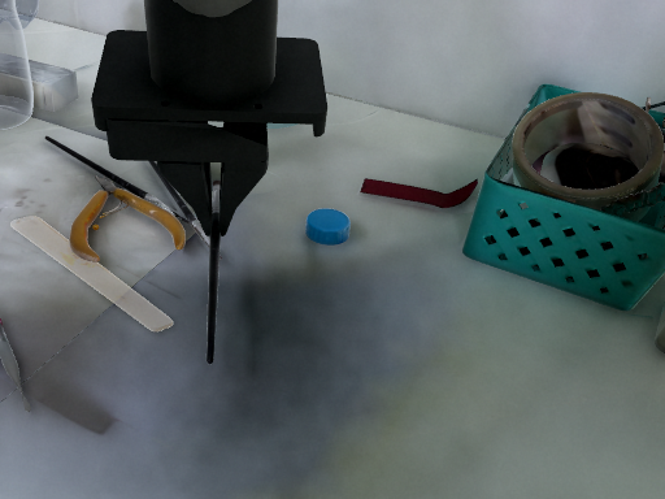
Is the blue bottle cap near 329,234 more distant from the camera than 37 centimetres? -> yes
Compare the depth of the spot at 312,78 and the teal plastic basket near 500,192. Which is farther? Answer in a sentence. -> The teal plastic basket near 500,192 is farther.
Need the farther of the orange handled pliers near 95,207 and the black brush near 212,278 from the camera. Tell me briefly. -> The orange handled pliers.
